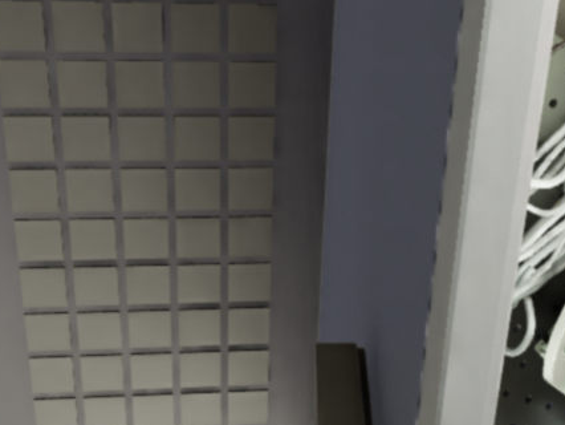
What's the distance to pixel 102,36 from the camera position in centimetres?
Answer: roughly 28.6 cm
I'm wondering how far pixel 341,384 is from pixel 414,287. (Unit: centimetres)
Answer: roughly 3.2 cm
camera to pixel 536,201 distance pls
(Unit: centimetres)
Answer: roughly 59.5 cm
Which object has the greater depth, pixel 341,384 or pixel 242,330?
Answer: pixel 242,330
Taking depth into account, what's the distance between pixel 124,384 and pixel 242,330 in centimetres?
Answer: roughly 5.2 cm
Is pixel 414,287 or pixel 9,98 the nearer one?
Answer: pixel 414,287
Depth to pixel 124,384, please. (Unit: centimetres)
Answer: roughly 33.8 cm
